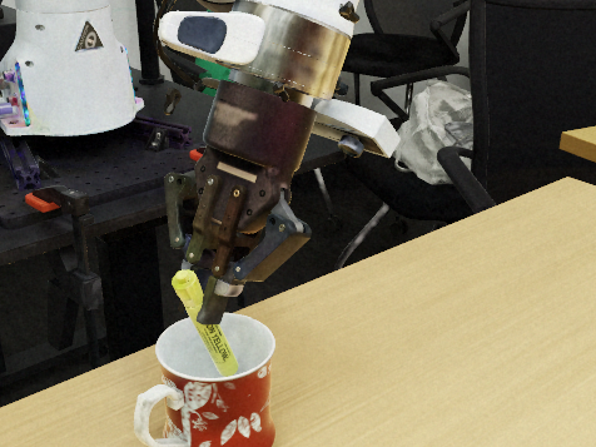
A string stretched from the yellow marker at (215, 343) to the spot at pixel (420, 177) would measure 133.5 centimeters.
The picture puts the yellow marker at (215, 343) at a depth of 59.3 centimeters.
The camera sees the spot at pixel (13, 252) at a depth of 76.2 centimeters.
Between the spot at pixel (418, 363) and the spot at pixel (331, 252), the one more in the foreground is the spot at pixel (418, 363).
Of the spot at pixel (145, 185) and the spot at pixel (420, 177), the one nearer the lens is the spot at pixel (145, 185).
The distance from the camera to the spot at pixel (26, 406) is 66.4 centimeters.
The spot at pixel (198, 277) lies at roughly 57.3 centimeters from the camera.
